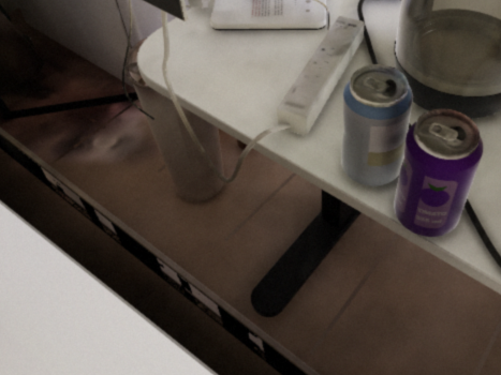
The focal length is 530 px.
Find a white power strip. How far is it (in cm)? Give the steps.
Location: (306, 94)
Endpoints: (305, 64), (336, 82)
Size in the image = √((336 - 305)² + (82 - 64)²) = 36 px
Actual size ≈ 4.5 cm
Distance = focal length · actual size / size in the image = 530 · 4.5 / 36 = 66.2 cm
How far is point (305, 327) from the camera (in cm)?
122.2
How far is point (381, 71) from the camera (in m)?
0.515
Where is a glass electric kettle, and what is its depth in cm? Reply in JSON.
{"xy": [474, 45], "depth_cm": 54.3}
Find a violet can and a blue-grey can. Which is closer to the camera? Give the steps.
Violet can: at (438, 150), depth ≈ 44.1 cm
Blue-grey can: at (372, 156), depth ≈ 52.3 cm
Depths: 44.1 < 52.3
Answer: violet can
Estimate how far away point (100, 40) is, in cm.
172.3
